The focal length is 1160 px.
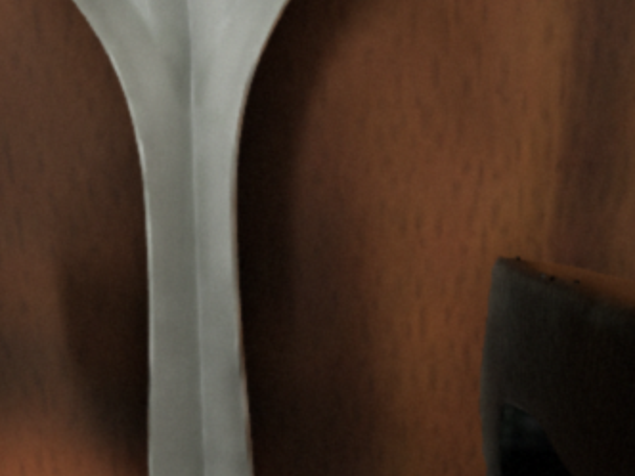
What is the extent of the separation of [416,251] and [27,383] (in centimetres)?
4.0

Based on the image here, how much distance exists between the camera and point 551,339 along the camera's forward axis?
0.208 feet

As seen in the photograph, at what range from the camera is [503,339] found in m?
0.080

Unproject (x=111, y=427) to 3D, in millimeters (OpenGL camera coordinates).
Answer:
(-20, -19, -116)

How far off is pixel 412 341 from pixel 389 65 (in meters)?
0.027

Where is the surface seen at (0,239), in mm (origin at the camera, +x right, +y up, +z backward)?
(-29, 0, -108)

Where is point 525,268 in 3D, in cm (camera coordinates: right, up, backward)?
(1.3, -0.2, -7.4)

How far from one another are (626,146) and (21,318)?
0.058 m

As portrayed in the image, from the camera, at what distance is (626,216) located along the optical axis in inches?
4.17

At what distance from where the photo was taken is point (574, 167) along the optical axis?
10.4 centimetres

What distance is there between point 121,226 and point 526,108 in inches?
1.51

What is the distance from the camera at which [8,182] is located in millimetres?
106

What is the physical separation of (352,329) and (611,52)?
1.38 inches

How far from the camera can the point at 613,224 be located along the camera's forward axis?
0.106 m

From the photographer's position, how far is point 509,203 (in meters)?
0.106

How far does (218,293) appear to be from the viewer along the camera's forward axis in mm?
103

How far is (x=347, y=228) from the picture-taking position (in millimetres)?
107
